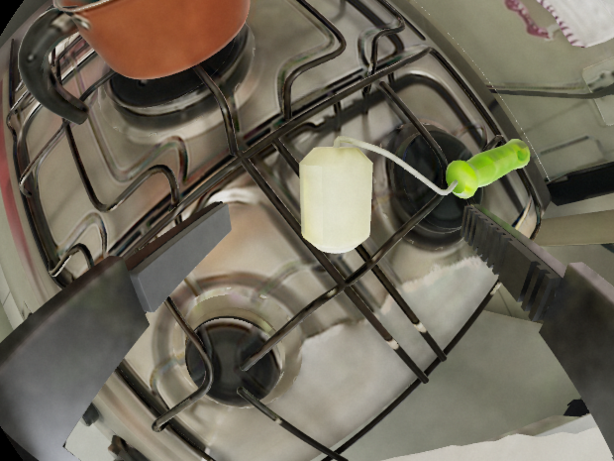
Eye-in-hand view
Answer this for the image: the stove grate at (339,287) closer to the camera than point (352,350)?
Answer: Yes.
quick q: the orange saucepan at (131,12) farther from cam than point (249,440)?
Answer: No.
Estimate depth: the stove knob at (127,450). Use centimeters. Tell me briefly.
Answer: Approximately 17.2 cm.
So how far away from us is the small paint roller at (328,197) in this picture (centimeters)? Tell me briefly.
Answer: I'd estimate 11.8 cm.
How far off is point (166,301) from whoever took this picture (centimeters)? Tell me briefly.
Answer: 15.6 cm, roughly.
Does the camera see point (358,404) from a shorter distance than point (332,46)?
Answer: Yes.
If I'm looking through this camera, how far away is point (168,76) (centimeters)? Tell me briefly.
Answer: Somewhere near 17.7 cm.
